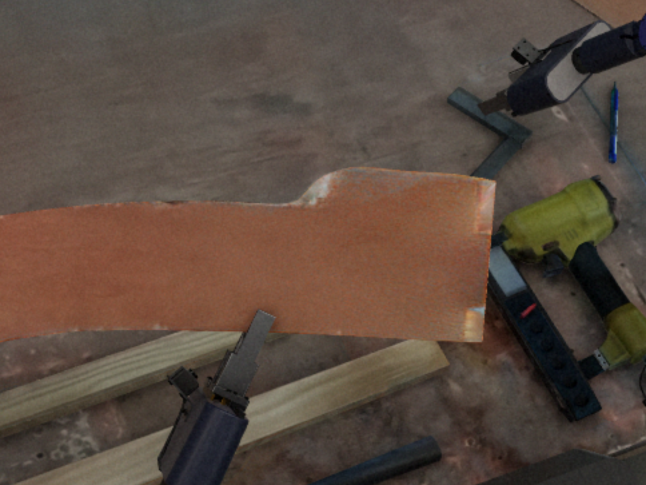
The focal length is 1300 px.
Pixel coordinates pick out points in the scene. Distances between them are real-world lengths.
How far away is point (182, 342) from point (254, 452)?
0.547 feet

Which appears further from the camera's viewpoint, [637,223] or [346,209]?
[637,223]

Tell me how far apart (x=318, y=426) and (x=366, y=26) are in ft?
2.27

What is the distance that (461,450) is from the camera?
158.9 cm

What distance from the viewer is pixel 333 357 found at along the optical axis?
65.10 inches

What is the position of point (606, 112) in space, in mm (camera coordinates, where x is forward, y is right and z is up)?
(1935, 428, 196)

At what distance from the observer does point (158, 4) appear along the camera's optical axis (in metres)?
1.99

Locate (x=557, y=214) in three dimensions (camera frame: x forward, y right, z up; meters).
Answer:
(1.741, 0.317, 0.038)

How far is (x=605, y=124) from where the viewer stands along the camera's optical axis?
192.1 cm

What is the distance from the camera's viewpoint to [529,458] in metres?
1.59

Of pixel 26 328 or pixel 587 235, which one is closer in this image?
pixel 26 328

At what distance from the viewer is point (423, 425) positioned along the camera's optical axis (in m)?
1.61

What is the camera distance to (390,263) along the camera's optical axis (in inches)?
51.24

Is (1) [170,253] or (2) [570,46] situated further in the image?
(2) [570,46]

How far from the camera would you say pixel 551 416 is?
1626 mm

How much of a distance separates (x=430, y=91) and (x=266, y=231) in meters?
0.72

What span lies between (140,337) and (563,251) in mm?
564
